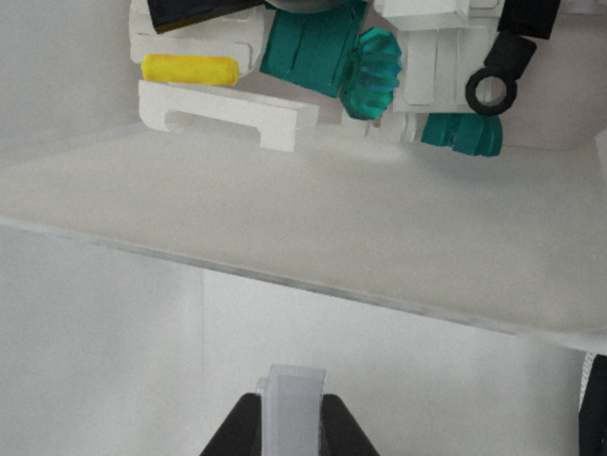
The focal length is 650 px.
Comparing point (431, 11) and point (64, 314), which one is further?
point (64, 314)

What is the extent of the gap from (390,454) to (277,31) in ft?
0.324

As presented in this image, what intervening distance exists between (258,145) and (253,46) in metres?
0.017

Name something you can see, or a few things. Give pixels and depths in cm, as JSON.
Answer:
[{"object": "white bridge-shaped block", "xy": [280, 118], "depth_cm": 11.0}, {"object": "teal fluted disc", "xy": [382, 66], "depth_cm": 10.7}, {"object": "black eyelet", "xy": [509, 59], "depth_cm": 10.2}, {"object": "yellow rod", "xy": [178, 66], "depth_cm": 10.9}]

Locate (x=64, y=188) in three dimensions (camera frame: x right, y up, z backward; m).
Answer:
(-0.032, 0.005, -0.085)

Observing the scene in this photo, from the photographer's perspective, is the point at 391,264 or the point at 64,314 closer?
the point at 391,264

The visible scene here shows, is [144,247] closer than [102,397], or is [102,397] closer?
[144,247]

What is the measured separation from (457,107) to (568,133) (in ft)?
0.072

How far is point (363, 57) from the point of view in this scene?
107 mm

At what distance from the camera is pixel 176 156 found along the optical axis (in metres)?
0.104

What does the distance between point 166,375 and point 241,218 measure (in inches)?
3.27

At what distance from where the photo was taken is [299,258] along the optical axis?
6.8cm

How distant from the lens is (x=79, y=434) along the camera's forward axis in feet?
0.411

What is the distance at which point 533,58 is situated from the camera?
0.385ft

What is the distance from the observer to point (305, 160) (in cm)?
10.6

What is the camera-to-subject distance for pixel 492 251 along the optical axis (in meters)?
0.073

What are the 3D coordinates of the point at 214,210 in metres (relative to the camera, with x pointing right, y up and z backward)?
(-0.011, 0.002, -0.080)

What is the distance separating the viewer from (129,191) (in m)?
0.086
